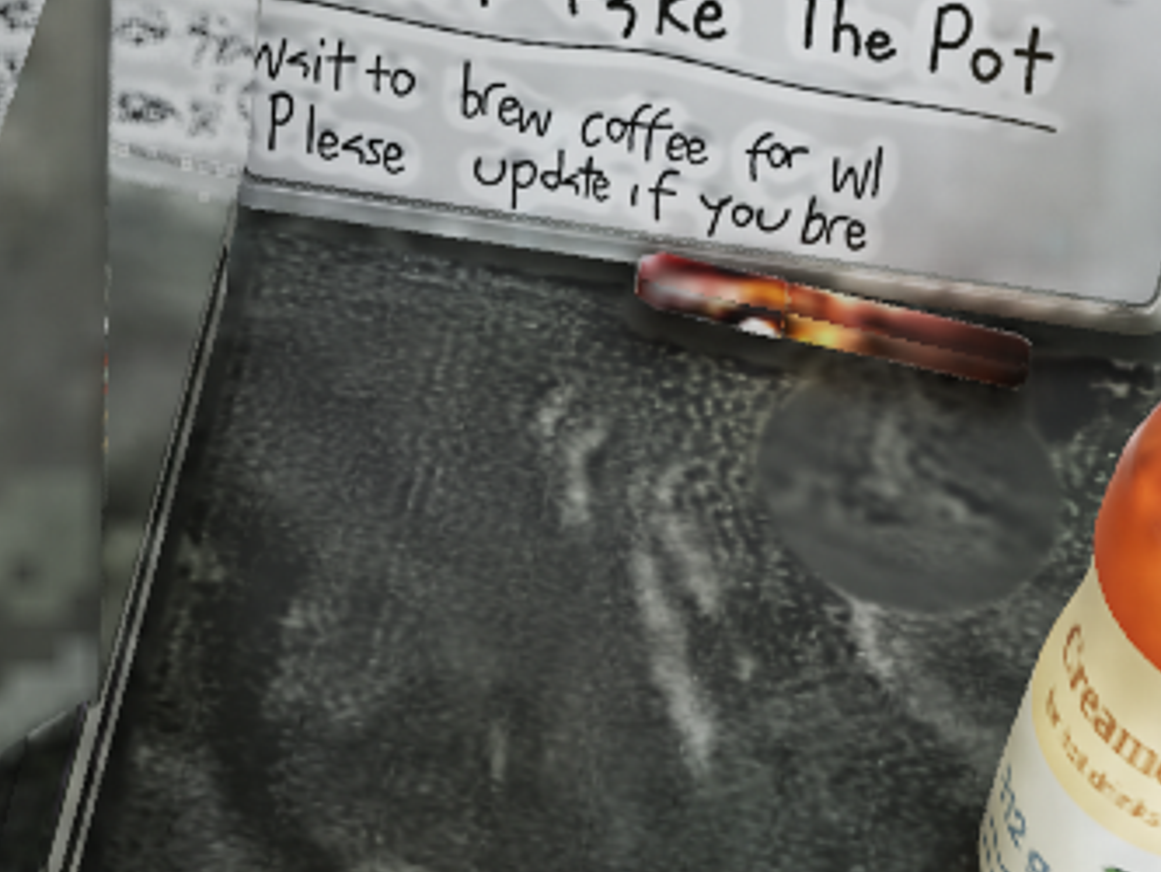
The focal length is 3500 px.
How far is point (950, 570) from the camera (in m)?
0.93
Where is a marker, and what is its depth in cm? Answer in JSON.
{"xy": [908, 340], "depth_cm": 95.7}
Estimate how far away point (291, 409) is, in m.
0.92
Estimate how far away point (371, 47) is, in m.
0.93
